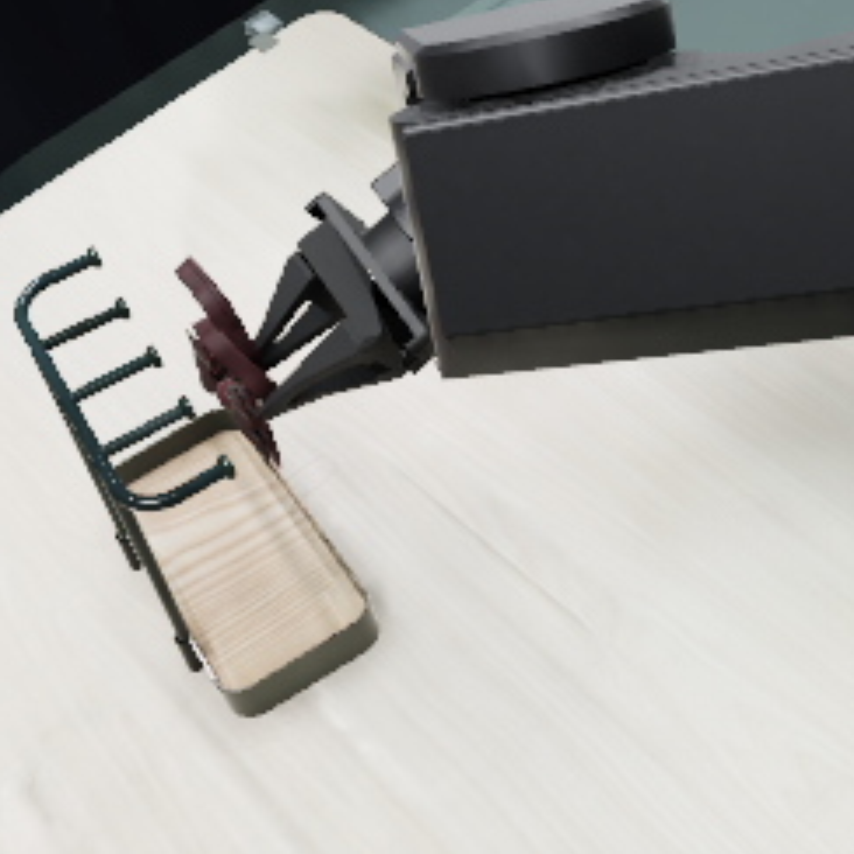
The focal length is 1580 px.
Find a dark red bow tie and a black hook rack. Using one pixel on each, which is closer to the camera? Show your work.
Dark red bow tie: at (222, 334), depth ≈ 80.6 cm
Black hook rack: at (215, 554), depth ≈ 95.7 cm
Compare the depths: 80.6 < 95.7
Closer: dark red bow tie
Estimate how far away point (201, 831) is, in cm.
85.0
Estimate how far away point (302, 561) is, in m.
0.939
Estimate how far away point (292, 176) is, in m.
1.182
